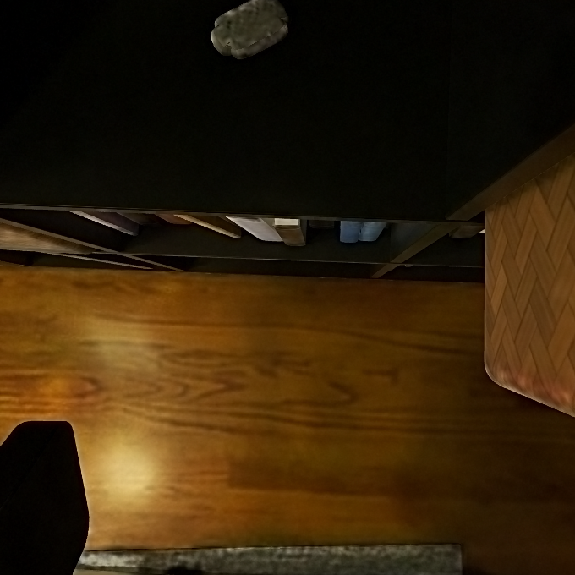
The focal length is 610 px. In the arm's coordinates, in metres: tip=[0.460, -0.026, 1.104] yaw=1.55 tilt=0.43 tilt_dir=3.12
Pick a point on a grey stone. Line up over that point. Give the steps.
Grey stone: pixel (257, 30)
Spot straight below the gripper: (327, 318)
Offset right in the picture ~ -0.049 m
Offset up in the picture ~ 0.200 m
Picture right, in the arm's axes = (cos(yaw), sin(yaw)) = (cos(1.55), sin(1.55)) = (0.021, 1.000)
Picture up, in the arm's axes = (-sin(yaw), cos(yaw)) = (-1.000, 0.021)
Move = offset right * picture right + offset up * picture up = -0.049 * (0.021, 1.000) + 0.200 * (-1.000, 0.021) = (-0.201, -0.045) m
Target = tip + move = (0.460, -0.026) + (-0.201, -0.045) = (0.259, -0.071) m
Length of the move = sqrt((-0.201)**2 + (-0.045)**2) = 0.206 m
Lined up before the move (within 0.02 m)? 0.206 >= 0.02, so no
